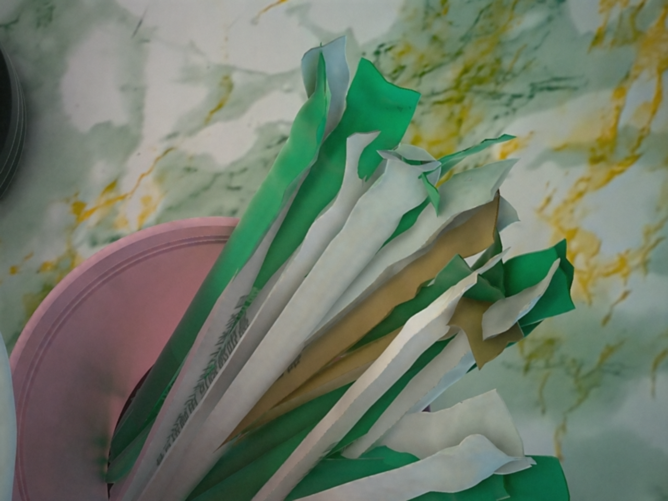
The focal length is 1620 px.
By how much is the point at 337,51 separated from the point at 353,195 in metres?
0.04

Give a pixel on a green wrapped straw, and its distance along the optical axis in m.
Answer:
(270, 206), 0.363 m

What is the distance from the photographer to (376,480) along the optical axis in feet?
1.17

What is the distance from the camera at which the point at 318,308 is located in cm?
38.2

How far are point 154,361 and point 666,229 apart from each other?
17.7 cm

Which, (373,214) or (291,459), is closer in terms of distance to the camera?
(373,214)

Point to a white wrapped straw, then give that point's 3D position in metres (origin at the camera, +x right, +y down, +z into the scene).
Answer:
(327, 279), at (-0.002, 0.007, 0.372)

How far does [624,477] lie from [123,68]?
220 millimetres

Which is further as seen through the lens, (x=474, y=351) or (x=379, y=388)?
(x=379, y=388)

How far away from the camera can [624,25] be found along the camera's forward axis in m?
0.56

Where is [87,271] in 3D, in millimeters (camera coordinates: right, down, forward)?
(-60, 5, 391)

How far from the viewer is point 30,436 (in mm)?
412

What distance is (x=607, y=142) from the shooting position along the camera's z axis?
1.806ft

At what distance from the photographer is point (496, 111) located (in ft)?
1.82

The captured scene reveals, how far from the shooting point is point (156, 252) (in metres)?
0.41

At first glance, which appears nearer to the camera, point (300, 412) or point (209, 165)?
point (300, 412)

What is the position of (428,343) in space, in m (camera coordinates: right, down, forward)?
(0.020, 0.020, 0.349)

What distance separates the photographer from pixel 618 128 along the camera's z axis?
55.1 centimetres

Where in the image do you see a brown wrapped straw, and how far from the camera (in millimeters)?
(463, 245), 340 millimeters

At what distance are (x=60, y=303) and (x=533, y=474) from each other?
12.9 centimetres
